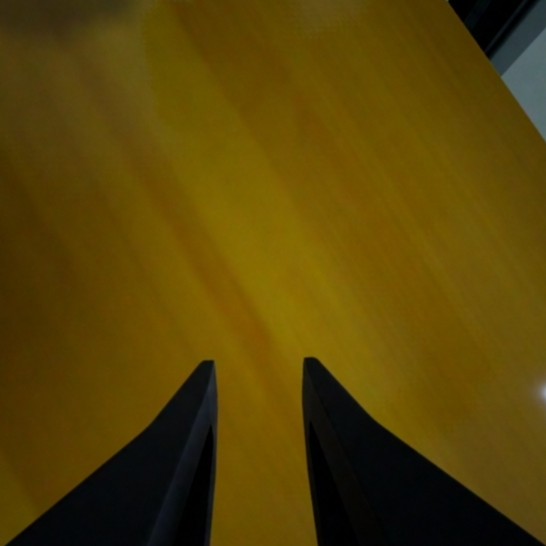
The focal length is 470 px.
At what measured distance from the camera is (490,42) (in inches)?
24.17

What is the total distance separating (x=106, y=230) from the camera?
10.72 inches

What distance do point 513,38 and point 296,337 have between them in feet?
1.857

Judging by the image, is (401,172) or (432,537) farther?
(401,172)

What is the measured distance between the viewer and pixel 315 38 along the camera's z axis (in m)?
0.295

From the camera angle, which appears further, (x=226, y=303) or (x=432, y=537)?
(x=226, y=303)

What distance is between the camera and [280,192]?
27.9cm

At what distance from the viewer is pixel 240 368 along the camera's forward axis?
0.863 feet

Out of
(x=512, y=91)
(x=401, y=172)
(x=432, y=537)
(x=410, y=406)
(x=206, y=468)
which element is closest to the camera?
(x=432, y=537)

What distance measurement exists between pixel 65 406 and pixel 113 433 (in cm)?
3.1

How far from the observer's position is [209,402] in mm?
93

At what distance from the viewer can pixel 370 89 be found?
291mm

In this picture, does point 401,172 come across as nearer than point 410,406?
No

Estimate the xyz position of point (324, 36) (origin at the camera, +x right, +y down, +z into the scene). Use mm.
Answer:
(32, -145, 295)

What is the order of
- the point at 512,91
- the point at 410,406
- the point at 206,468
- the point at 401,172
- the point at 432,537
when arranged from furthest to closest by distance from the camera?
the point at 512,91
the point at 401,172
the point at 410,406
the point at 206,468
the point at 432,537

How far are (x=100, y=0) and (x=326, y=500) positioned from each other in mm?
317

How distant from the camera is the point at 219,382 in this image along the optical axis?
0.262 metres

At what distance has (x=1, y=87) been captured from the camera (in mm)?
283

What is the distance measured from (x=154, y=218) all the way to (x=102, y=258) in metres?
0.038

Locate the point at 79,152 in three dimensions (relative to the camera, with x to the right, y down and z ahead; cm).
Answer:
(-11.5, -7.1, 27.9)

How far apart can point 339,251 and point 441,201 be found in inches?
2.67

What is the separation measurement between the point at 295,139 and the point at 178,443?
0.241 metres

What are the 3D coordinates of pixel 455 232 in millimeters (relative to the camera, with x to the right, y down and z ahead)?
(107, -24, 279)
